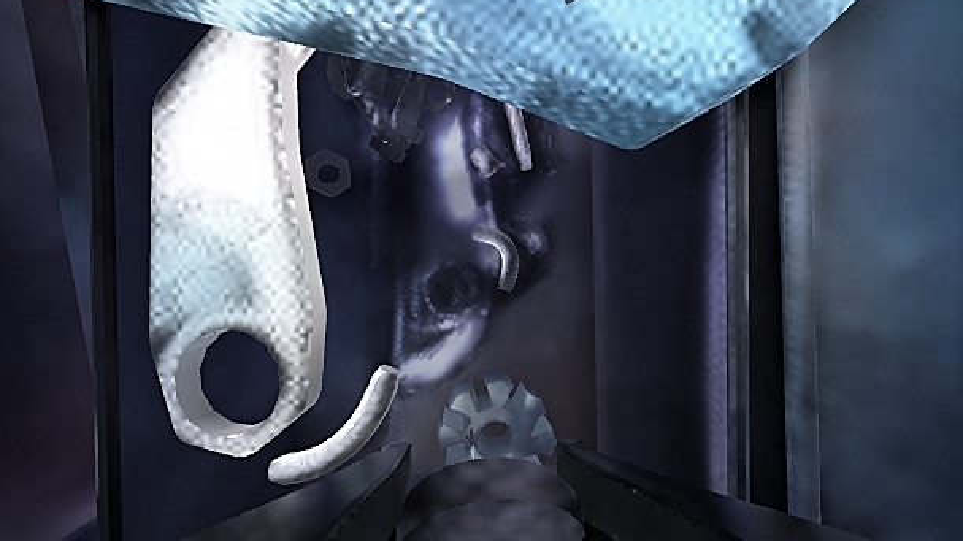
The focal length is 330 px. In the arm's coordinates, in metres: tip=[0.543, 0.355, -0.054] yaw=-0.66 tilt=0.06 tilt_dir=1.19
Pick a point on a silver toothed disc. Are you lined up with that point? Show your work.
Silver toothed disc: pixel (519, 438)
Going straight down, the gripper lands at: (477, 422)
Gap right in the picture: about 0.011 m
Gap up in the picture: about -0.004 m
Picture right, in the arm's axes = (cos(yaw), sin(yaw)) = (cos(-0.66), sin(-0.66)) = (0.790, -0.613)
Picture up, in the arm's axes = (-sin(yaw), cos(yaw)) = (0.613, 0.790)
Move = gap right * picture right + gap up * picture up = 0.011 * (0.790, -0.613) + (-0.004) * (0.613, 0.790) = (0.006, -0.010) m
Target = tip + move = (0.543, 0.355) + (0.006, -0.010) = (0.549, 0.345) m
Distance to move = sqrt(0.006^2 + (-0.010)^2) = 0.012 m
Lined up (within 0.02 m)? 0.012 < 0.02, so yes
